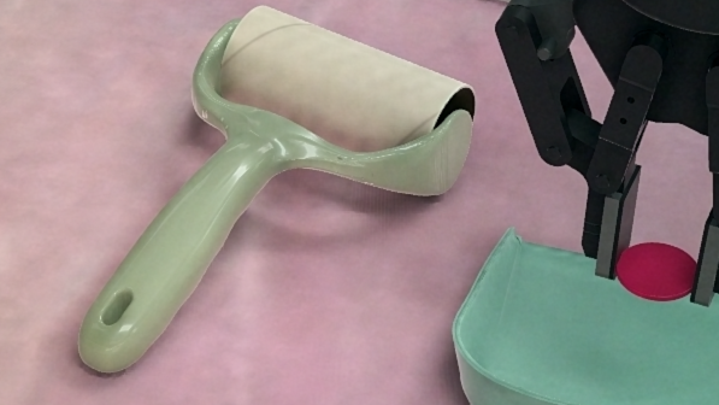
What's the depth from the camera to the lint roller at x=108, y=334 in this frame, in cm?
87.8 cm

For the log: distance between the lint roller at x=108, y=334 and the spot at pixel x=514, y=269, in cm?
16.8 cm

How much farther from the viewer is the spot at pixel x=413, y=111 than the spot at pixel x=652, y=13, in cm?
22.7 cm

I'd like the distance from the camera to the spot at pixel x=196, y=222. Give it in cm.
90.2 cm

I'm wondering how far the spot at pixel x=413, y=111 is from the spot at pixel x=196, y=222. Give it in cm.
11.1 cm

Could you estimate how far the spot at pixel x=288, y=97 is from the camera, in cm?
98.4 cm

